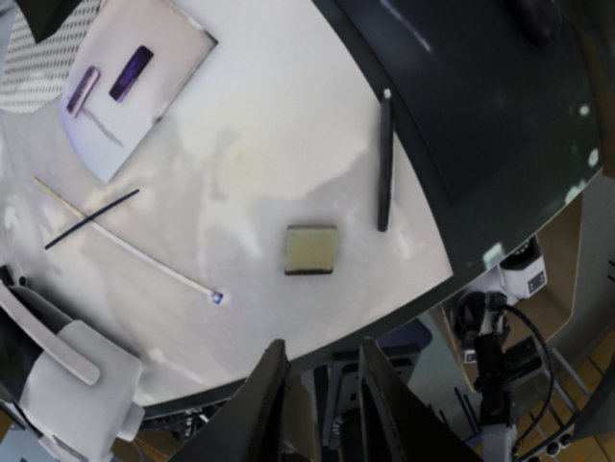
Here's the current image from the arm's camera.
I need the distance between the fingertips and the black pen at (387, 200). Answer: 10.2 cm.
would 20 cm of forward travel leave the gripper short of pixel (26, 240)
Yes or no? Answer: No.
Which direction, up or down in its own view, must the hand go to point right at the dark purple block at (139, 56)? Answer: Up.
In this picture, the dark purple block at (139, 56) is left of the gripper or right? Answer: Left.
